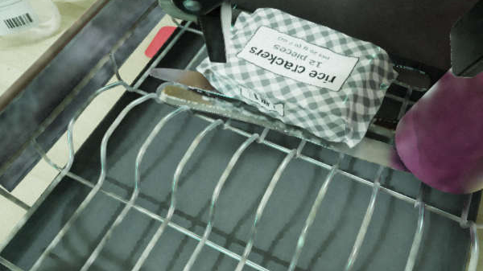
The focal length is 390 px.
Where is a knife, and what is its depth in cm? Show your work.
Location: (199, 100)
Edge pixels: (157, 88), (401, 159)
Size in pixels = √((401 - 157)² + (159 - 88)²) = 254 px
Physical size ≈ 20.1 cm
Distance = focal length × physical size / size in pixels = 390 × 20.1 / 254 = 30.9 cm
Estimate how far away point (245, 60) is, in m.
0.293
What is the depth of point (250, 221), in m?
0.305
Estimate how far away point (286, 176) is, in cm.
32.3
